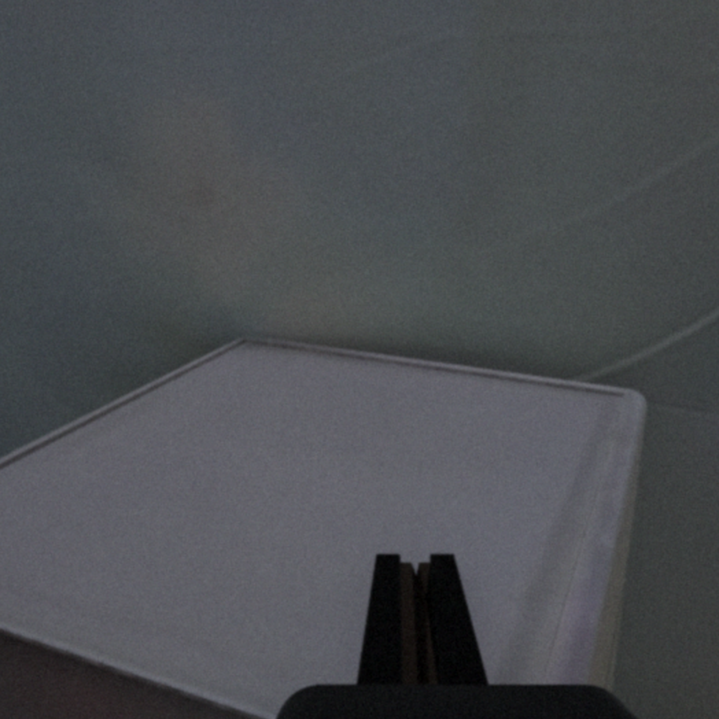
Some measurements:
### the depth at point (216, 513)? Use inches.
8.3 in

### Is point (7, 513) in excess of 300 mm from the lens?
nope

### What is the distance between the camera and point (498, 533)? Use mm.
200 mm

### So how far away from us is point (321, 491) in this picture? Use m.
0.222 m

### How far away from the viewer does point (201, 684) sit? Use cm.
15.1 cm

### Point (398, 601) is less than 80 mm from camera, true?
nope

